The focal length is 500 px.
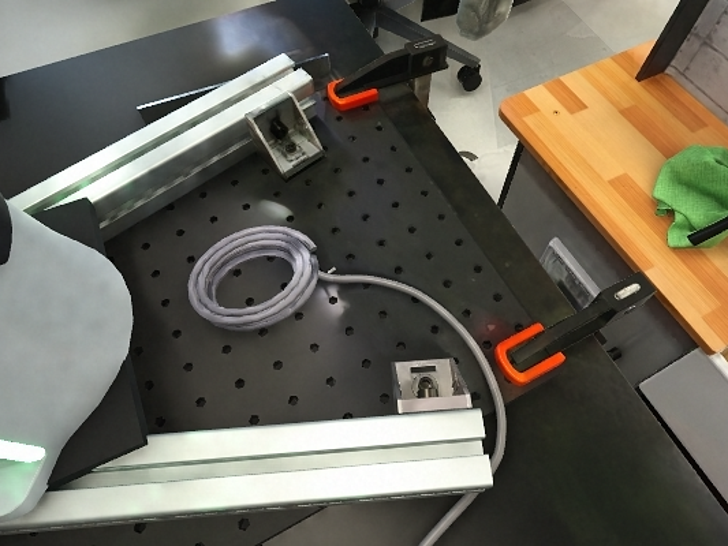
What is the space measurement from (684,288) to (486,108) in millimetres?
1046

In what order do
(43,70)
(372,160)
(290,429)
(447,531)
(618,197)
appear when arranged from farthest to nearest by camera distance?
(618,197) > (43,70) > (372,160) > (447,531) > (290,429)

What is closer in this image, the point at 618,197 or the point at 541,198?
the point at 618,197

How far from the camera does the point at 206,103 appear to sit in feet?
1.254

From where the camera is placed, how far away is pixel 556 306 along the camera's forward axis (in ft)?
1.151

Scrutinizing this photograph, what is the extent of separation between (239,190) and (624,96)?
1.804 ft

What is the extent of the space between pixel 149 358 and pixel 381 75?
0.948 feet

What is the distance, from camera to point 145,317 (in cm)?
34.3

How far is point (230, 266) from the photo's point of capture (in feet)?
1.166

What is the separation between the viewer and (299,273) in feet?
1.109

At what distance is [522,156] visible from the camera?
2.212ft

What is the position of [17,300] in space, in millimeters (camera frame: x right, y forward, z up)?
(-147, 220, -12)

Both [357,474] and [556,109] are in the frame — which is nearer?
[357,474]

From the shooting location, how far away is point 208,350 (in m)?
0.331

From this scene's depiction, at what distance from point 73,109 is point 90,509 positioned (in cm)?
35.2

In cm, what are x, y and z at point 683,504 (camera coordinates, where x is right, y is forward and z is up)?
(19.0, 28.8, -13.8)

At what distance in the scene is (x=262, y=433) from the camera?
0.266m
